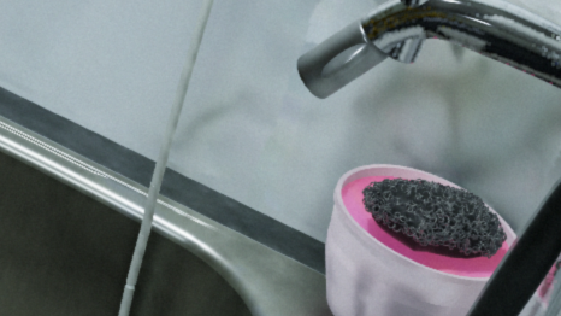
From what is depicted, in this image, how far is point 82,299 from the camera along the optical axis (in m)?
1.510

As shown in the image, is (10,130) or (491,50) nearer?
(491,50)

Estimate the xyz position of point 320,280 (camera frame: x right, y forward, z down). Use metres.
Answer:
(0.024, 1.489, 0.074)

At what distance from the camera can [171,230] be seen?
4.854 ft

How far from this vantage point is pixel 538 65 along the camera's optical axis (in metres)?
1.090

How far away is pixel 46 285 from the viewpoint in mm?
1514

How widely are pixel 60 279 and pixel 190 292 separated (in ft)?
0.283

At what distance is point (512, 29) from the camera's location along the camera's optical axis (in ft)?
3.569

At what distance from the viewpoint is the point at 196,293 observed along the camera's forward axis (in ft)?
4.854

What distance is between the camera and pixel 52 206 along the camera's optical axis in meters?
1.496

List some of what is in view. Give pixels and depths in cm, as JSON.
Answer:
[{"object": "white cord", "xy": [183, 82], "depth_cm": 139.7}, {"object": "silver sink tap", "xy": [423, 11], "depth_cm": 109.6}]

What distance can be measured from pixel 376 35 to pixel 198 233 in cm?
40.2

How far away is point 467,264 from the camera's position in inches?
56.90

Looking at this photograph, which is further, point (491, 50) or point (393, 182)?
point (393, 182)

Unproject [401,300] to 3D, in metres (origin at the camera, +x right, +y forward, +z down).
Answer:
(0.069, 1.406, 0.082)

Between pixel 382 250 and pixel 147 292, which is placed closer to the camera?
pixel 382 250

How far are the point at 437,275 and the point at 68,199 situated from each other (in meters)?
0.244

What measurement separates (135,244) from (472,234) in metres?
0.209
